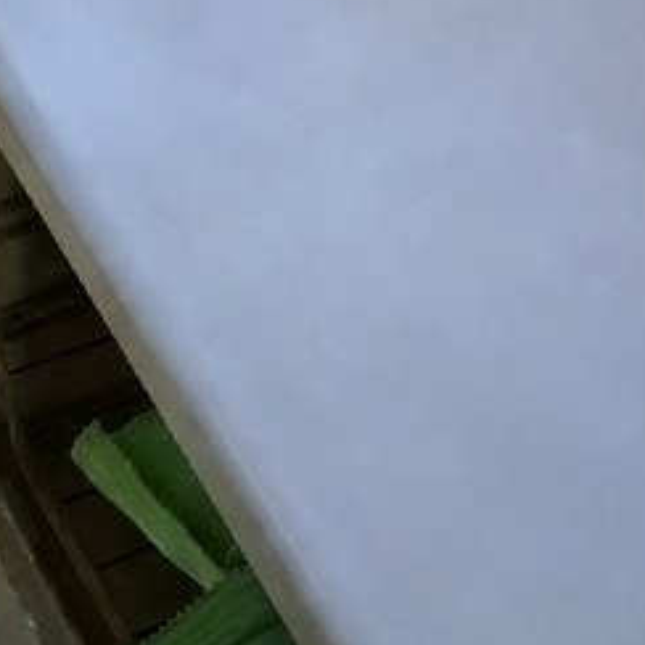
Question: Which is nearer to the camera, would you say: the spot at column 371, row 62 or the oven rack located at column 1, row 376?
Answer: spot at column 371, row 62

Question: Tell me if the spot at column 268, row 210 is beyond 10 centimetres from the camera. True or false?
Answer: True.

Question: As seen in the photo, which lies farther from the camera: the spot at column 329, row 96 or the spot at column 479, row 466?
Answer: spot at column 329, row 96

Question: Checking: how far is the spot at column 72, row 218 from my camera right now (centimeters)?
Answer: 31.3

Question: Checking: how far is the spot at column 122, row 307 from my camera right now (centimeters)?
Answer: 30.2

